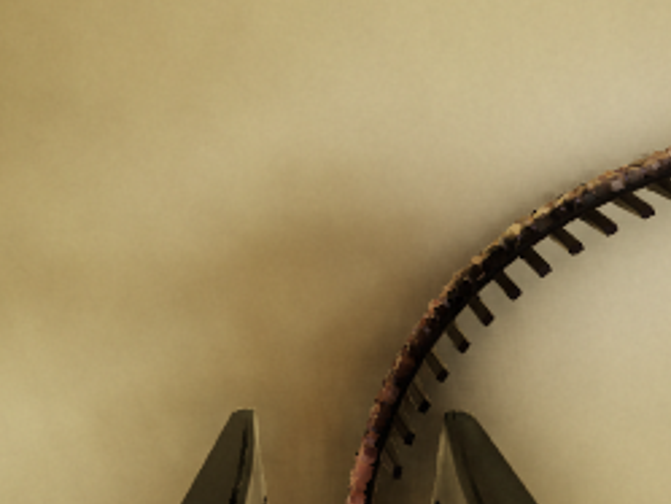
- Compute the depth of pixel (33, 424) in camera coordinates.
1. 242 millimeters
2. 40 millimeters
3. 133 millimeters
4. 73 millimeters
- 3
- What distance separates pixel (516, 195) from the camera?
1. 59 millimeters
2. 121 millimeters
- 2
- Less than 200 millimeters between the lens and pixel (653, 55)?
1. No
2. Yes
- 2
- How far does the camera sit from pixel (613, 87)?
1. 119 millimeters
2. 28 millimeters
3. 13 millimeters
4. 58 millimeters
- 1
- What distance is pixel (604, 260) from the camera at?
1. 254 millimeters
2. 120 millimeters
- 2
